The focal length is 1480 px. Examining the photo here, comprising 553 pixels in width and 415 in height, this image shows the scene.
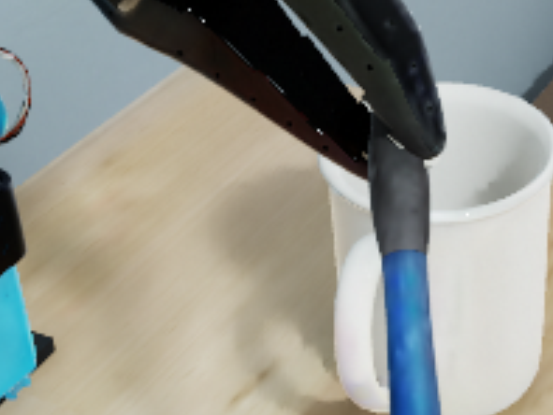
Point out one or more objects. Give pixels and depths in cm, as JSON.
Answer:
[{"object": "blue writing utensil", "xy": [408, 192], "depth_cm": 30.7}]

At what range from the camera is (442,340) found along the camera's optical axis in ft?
1.55

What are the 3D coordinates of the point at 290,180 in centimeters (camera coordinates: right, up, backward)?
(0.6, 1.1, -63.1)

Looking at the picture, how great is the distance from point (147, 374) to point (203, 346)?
0.02 m

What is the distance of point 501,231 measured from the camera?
1.482 feet

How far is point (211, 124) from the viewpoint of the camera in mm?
672

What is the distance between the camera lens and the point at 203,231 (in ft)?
1.99

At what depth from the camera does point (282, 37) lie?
33.2 cm

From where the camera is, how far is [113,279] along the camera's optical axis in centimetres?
58.7

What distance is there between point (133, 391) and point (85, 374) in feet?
0.07

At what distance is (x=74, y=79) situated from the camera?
84.0 cm

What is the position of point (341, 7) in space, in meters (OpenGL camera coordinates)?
(0.013, 0.040, -0.296)

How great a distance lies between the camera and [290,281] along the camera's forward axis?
576 mm
